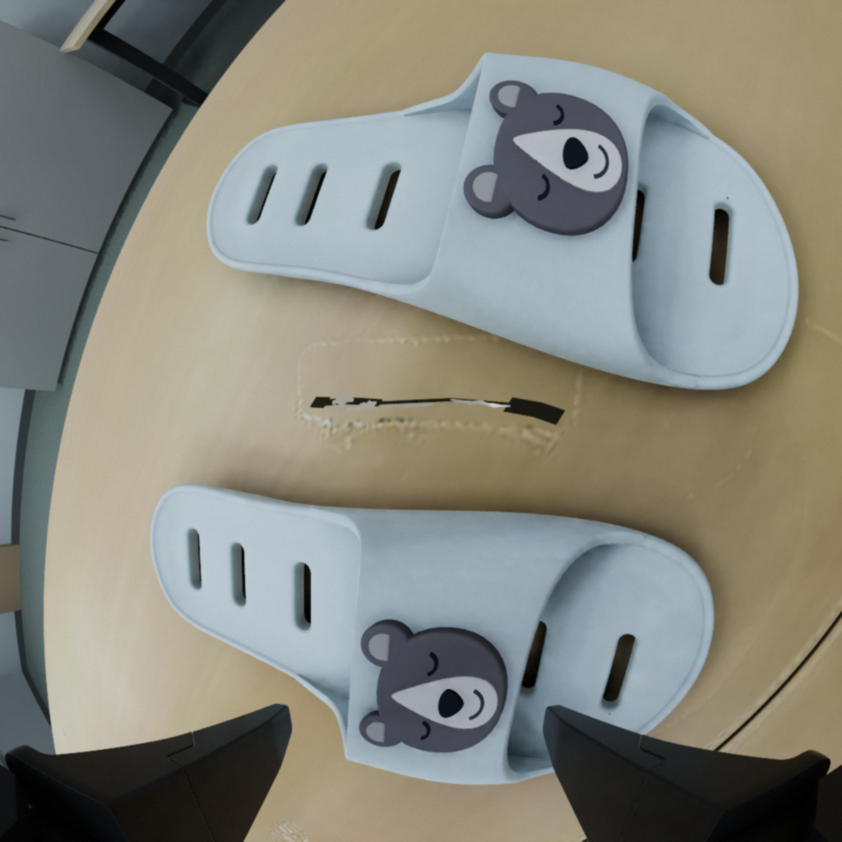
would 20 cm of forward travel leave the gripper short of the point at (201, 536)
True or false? false
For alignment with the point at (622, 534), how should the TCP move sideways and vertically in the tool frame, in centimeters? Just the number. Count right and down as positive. 6.0, -5.2
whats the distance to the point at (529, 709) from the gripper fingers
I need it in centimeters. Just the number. 5.3
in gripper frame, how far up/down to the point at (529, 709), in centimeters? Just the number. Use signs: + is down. 1.9
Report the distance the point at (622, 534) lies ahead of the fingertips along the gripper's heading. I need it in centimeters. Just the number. 1.2
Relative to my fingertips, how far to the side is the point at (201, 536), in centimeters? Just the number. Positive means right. -10.5
